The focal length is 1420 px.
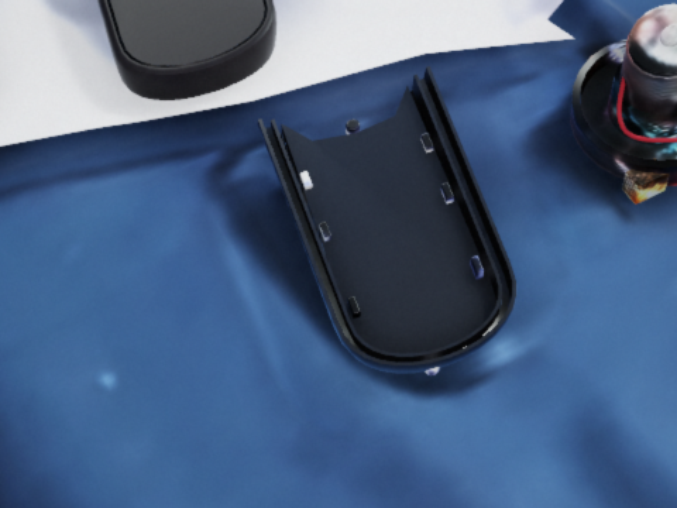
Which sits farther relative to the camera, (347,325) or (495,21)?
(495,21)

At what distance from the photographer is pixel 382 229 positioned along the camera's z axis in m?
0.43

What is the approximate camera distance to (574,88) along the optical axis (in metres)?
0.46

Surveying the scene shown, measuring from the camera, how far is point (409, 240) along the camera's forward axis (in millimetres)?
433

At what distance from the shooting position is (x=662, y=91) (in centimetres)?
43.2

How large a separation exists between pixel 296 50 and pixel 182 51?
4.1cm

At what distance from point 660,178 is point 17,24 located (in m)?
0.23

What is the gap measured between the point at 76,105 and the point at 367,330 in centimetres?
12.8

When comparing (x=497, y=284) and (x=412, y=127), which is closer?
(x=497, y=284)

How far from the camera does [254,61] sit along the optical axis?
1.521 feet

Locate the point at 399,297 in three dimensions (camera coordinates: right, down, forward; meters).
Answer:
(0.018, 0.013, 0.422)

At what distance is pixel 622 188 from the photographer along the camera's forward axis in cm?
45.1

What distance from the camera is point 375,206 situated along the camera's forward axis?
43.9cm

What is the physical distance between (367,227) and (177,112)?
76 mm

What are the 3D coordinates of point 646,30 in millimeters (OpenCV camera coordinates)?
(94, -68, 433)

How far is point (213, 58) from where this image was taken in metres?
0.46
